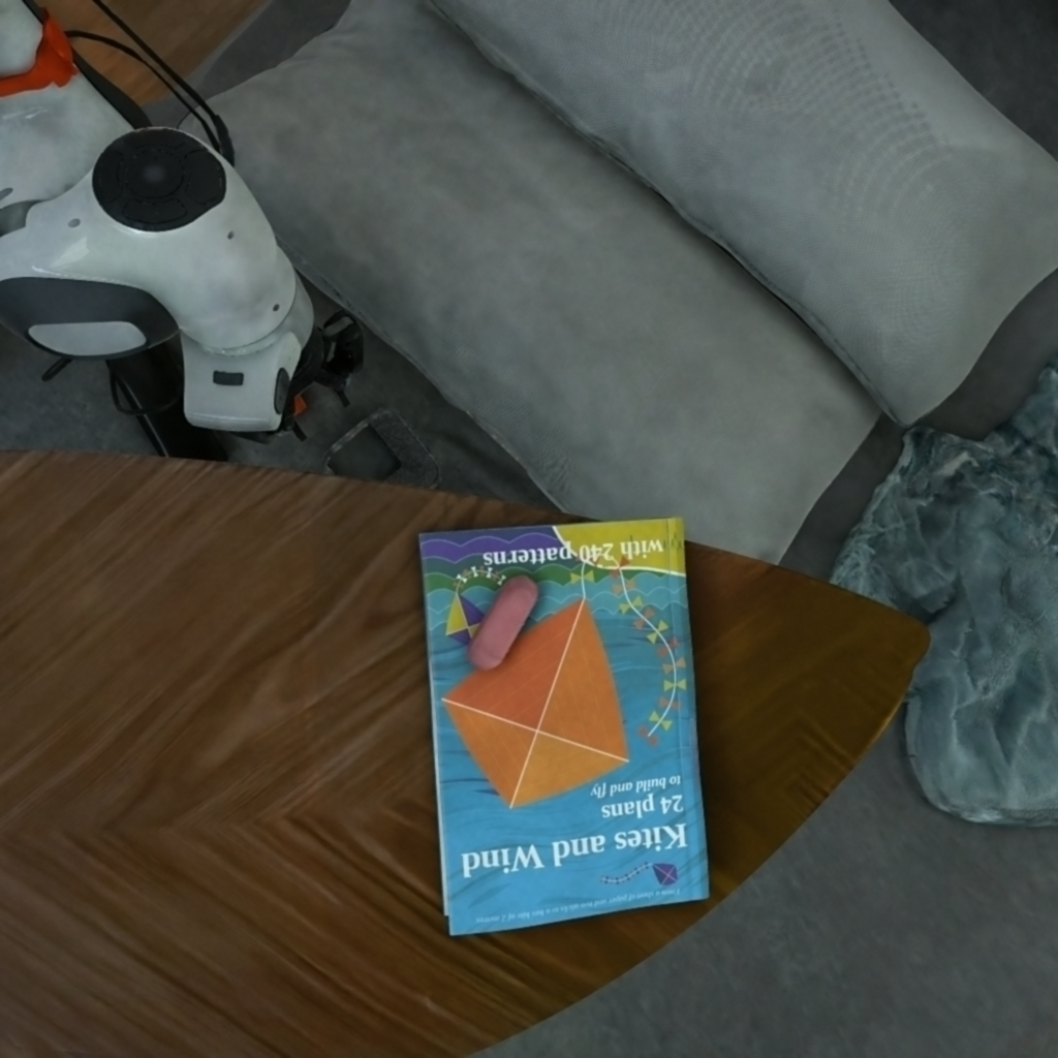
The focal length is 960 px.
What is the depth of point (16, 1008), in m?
0.535
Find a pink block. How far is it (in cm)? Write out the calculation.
Position in the image: (522, 600)
Edges: (477, 666), (528, 577)
Apparent span = sqrt((528 - 477)^2 + (666 - 577)^2) = 103 px
Actual span ≈ 5.9 cm
Depth = focal length * actual span / apparent span = 960 * 5.9 / 103 = 55.0 cm
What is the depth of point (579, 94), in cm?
89.0
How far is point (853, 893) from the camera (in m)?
1.152
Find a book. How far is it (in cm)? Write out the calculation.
Position in the image: (529, 750)
Edges: (551, 524), (577, 917)
Apparent span = sqrt((577 - 551)^2 + (917 - 524)^2) = 394 px
Actual span ≈ 23.3 cm
Depth = focal length * actual span / apparent span = 960 * 23.3 / 394 = 56.8 cm
